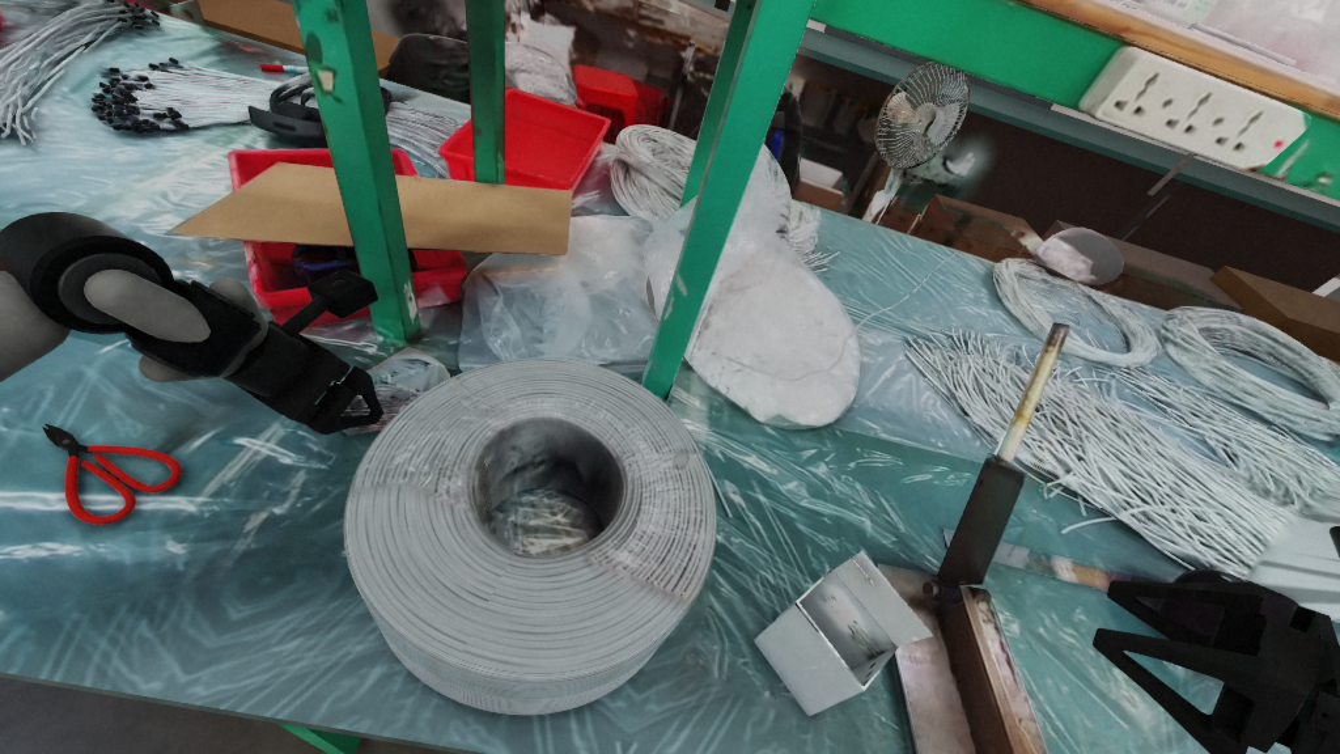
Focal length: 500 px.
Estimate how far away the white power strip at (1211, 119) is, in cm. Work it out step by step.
Physical size ≈ 17.1 cm
Opposite edges: (1102, 78), (1284, 147)
Size in the image = √((1284 - 1102)² + (147 - 78)²) = 195 px
Distance from the camera = focal length · physical size / size in the image = 500 · 17.1 / 195 = 43.8 cm
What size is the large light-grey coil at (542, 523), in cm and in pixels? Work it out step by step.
Physical size ≈ 30.1 cm
Opposite edges: (369, 610), (697, 446)
Size in the image = √((697 - 369)² + (610 - 446)²) = 367 px
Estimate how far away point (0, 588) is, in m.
0.409
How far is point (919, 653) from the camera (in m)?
0.558
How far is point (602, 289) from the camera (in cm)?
73.8
